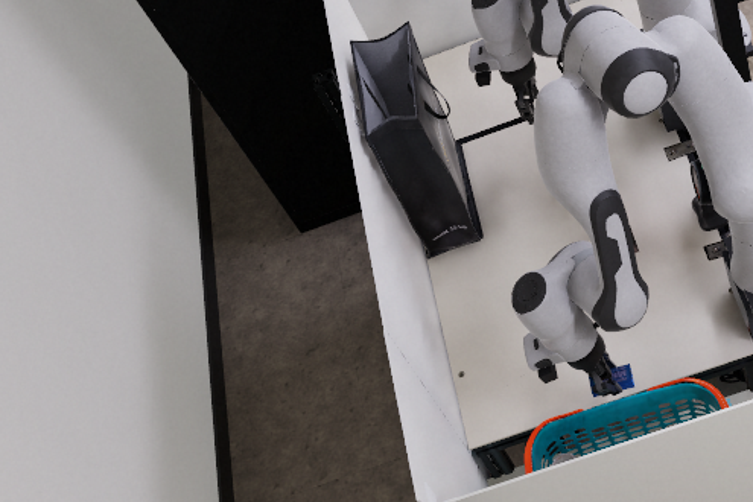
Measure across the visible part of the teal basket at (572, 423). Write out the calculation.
Physical size ≈ 36.9 cm
Opposite edges: (524, 450), (716, 388)
Size in the image = √((716 - 524)² + (450 - 388)²) = 202 px
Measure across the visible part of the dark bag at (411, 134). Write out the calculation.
Physical size ≈ 47.1 cm
Opposite edges: (380, 38), (449, 250)
Size in the image = √((449 - 380)² + (250 - 38)²) = 223 px
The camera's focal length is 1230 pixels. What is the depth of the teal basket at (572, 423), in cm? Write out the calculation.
Depth = focal length · physical size / size in the image = 1230 · 36.9 / 202 = 224.7 cm
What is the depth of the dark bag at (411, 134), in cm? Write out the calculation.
Depth = focal length · physical size / size in the image = 1230 · 47.1 / 223 = 259.8 cm
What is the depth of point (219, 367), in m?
3.681
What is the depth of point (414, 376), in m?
2.122
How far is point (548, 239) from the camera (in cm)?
260.3
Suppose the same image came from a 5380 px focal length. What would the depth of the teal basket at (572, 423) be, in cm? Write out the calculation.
Depth = focal length · physical size / size in the image = 5380 · 36.9 / 202 = 982.8 cm
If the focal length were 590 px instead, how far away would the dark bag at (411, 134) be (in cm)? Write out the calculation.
Depth = focal length · physical size / size in the image = 590 · 47.1 / 223 = 124.6 cm
